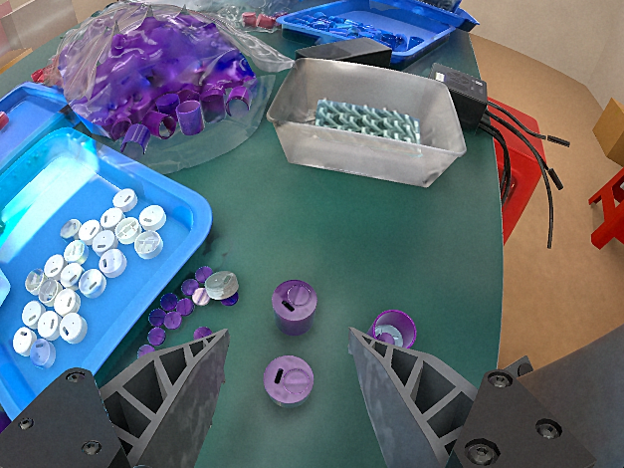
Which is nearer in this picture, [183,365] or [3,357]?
[183,365]

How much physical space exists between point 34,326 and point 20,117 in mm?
441

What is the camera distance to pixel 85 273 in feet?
0.69

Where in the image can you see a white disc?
(110, 270)

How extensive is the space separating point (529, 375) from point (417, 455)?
24.9 cm

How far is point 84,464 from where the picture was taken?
0.03 meters

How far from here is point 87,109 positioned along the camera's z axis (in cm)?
28.0

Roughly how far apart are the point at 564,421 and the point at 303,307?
198 mm

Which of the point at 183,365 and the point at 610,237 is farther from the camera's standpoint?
the point at 610,237

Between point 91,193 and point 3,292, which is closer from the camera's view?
point 3,292

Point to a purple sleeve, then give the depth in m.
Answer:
[188, 116], 0.305 m

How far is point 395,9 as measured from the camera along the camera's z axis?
614 mm

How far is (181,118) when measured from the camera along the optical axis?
1.009ft

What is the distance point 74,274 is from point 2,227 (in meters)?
0.16

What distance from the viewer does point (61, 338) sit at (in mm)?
184

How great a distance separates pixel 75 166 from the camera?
0.29 m

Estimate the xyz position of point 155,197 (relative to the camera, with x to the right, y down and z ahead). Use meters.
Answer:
(-0.134, -0.032, 0.254)

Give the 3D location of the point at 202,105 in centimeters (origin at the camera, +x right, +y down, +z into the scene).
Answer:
(-12.0, -14.3, 32.3)

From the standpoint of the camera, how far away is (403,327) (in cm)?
19.6
